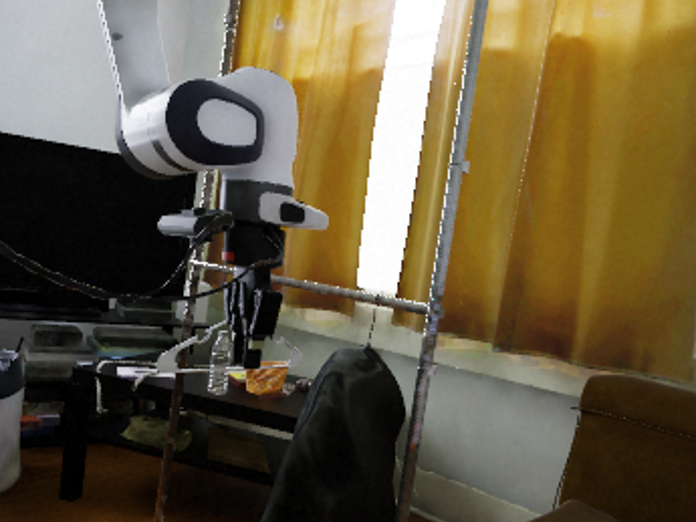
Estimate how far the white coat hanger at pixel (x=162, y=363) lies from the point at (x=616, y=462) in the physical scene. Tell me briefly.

Around 1041 mm, point to point.

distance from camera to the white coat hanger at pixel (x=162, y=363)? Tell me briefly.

Estimated at 1172 mm.

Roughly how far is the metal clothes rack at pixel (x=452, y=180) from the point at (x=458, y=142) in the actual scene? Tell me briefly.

That's roughly 65 mm.

